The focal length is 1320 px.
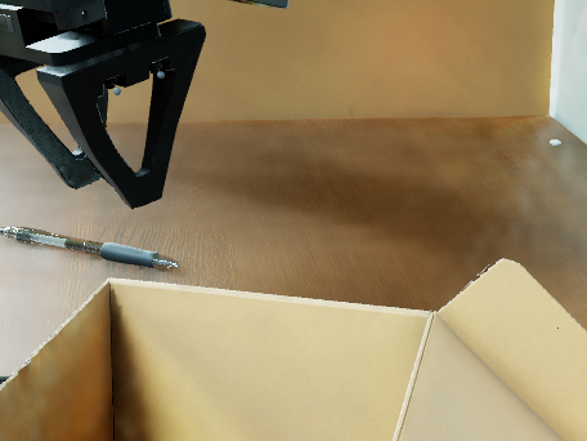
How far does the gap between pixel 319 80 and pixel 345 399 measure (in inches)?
29.07

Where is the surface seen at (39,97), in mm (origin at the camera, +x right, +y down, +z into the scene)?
(-235, -114, 1212)

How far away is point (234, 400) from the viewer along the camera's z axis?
53.9 cm

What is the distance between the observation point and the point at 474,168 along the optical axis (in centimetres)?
108.6

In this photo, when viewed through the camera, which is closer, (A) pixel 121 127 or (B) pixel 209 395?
(B) pixel 209 395

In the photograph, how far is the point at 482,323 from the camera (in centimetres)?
51.3

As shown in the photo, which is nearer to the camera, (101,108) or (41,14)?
(41,14)

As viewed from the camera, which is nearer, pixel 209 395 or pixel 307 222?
pixel 209 395

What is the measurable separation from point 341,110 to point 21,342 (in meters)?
0.580

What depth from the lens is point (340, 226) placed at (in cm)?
93.6

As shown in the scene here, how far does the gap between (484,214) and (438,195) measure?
0.056 meters

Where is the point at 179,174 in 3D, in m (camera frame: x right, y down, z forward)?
(-0.092, -0.037, 1.058)

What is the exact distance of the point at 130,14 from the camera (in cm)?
49.1

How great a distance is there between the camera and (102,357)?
53.3 centimetres

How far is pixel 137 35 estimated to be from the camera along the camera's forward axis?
0.499m

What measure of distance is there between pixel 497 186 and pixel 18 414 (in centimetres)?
64.4

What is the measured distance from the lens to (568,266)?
33.95 inches
